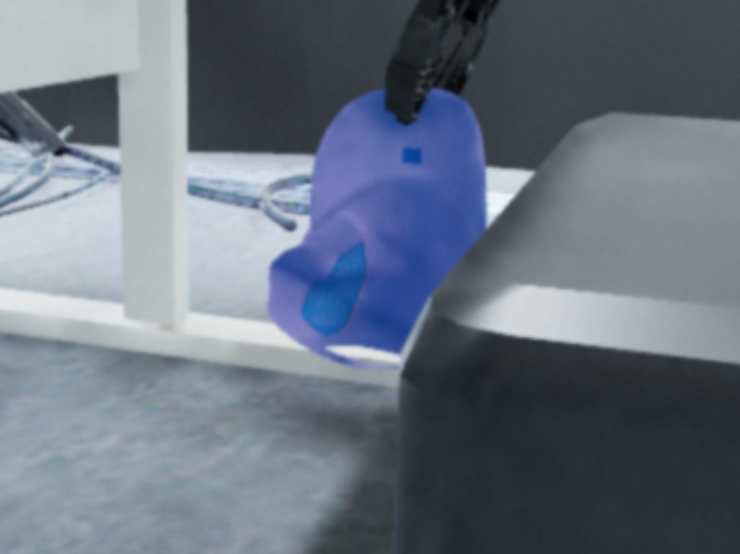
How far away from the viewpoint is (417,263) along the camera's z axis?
89.6 centimetres

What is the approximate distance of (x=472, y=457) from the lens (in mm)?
369

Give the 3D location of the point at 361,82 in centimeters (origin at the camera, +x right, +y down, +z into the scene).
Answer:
(-1.6, -36.6, 204.2)

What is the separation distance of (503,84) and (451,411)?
66.08 inches

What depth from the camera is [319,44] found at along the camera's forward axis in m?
2.032

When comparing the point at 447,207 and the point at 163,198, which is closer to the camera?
the point at 447,207

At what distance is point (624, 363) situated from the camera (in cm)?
35.3

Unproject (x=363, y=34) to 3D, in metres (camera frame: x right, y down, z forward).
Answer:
(-0.012, -0.450, 2.017)

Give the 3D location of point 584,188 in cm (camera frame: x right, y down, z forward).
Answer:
(10.9, -4.5, 55.6)

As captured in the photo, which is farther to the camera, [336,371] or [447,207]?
[336,371]

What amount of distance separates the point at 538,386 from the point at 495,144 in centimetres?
169.3

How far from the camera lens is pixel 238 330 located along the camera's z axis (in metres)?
1.006

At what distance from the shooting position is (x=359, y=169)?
840 millimetres

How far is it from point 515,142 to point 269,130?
46.7 centimetres

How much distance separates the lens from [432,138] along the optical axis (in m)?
0.812

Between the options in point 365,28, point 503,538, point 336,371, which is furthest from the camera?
point 365,28

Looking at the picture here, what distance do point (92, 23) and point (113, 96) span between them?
1.237 metres

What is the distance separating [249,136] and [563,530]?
1777 mm

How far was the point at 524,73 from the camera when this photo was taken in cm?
197.2

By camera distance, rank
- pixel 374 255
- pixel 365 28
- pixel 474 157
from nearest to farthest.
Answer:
pixel 474 157 → pixel 374 255 → pixel 365 28

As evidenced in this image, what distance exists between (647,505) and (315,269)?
0.553m

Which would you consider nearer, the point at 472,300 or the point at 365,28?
the point at 472,300

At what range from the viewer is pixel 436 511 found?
382 millimetres
